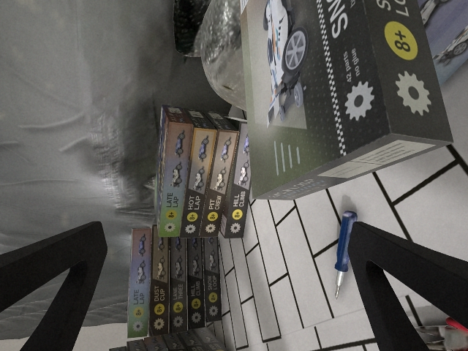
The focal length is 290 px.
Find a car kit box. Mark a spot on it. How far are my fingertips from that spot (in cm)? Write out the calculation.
Where the fingertips would meet: pixel (227, 235), depth ~ 10.9 cm
Car kit box: pixel (138, 273), depth ~ 63.1 cm
Forward = object depth - fingertip depth = 63.1 - 10.9 = 52.2 cm
Right of the fingertips ~ -20.7 cm
Down from the fingertips ~ 19.3 cm
Distance = sqrt(forward**2 + right**2 + down**2) = sqrt(52.2**2 + (-20.7)**2 + 19.3**2) = 59.4 cm
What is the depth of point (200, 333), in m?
0.734
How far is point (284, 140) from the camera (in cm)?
19.6
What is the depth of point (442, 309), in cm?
6.3
